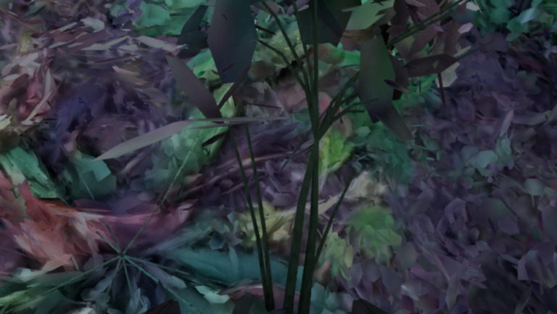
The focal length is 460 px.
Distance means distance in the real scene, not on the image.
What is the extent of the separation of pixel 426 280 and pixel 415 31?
183 millimetres

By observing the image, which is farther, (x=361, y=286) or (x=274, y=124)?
(x=274, y=124)

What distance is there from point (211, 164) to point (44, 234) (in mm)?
99

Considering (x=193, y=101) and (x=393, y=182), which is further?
(x=393, y=182)

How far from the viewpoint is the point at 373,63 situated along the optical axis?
0.427ft

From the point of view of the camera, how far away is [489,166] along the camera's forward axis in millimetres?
270

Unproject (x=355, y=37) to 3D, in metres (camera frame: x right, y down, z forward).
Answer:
(0.026, -0.041, 0.159)

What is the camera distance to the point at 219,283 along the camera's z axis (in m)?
0.25

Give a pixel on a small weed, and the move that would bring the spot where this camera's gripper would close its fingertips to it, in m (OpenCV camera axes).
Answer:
(227, 50), offset (-0.011, -0.069, 0.001)

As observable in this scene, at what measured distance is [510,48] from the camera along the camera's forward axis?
0.34 m

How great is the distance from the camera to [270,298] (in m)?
0.12

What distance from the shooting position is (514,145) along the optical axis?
0.28 metres

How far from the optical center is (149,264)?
0.826 feet

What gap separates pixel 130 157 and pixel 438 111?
0.670 ft

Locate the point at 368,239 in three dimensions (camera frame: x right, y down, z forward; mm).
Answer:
(51, 47, 265)

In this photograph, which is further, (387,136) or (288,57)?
(387,136)

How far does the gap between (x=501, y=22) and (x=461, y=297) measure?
204 mm

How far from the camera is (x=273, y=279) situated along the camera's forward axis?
26.0cm
